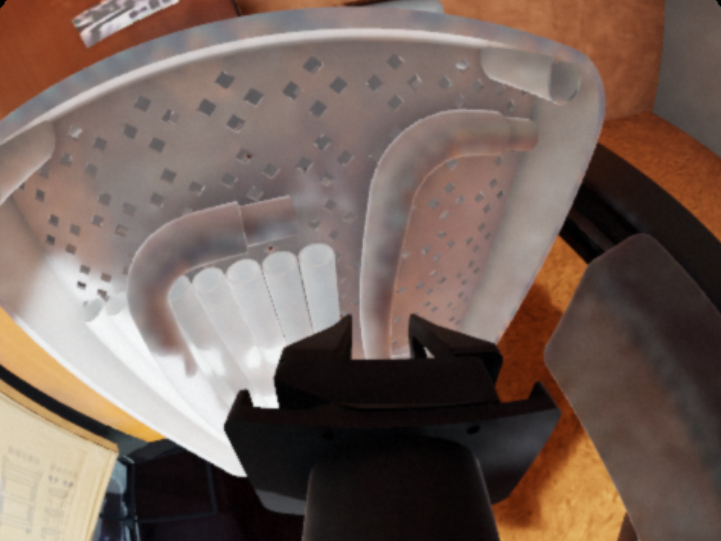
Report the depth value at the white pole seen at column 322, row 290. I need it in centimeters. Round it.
15 cm from the camera.

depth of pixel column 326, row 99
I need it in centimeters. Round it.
I'd say 11 cm.

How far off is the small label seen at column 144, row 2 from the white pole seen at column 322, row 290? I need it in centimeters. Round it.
Around 20 cm, point to point.

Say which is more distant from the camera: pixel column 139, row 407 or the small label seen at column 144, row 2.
Pixel column 139, row 407, by depth.

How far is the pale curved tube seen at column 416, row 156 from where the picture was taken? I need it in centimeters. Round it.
That's 11 cm.

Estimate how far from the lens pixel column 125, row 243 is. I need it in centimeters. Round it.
It's about 12 cm away.

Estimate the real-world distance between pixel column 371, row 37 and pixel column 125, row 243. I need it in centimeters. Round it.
14 cm or so.

